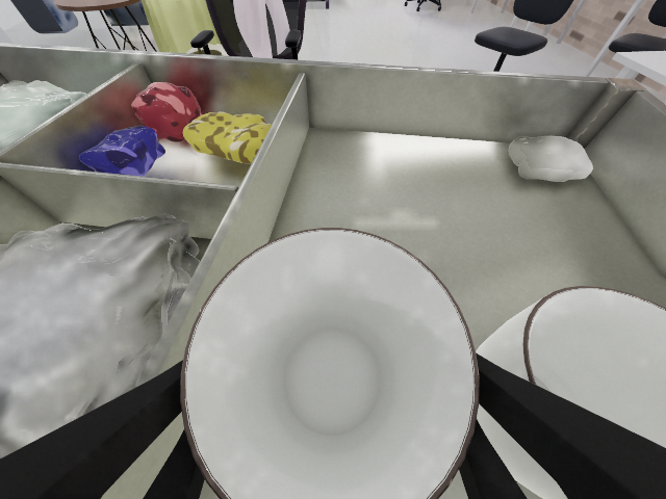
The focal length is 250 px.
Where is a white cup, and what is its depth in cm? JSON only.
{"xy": [325, 384], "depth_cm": 13.1}
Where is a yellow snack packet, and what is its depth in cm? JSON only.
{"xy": [231, 140], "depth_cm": 26.3}
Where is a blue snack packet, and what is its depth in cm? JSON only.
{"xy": [120, 151], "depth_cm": 23.7}
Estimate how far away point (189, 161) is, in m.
0.285
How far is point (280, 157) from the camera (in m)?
0.224
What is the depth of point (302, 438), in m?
0.113
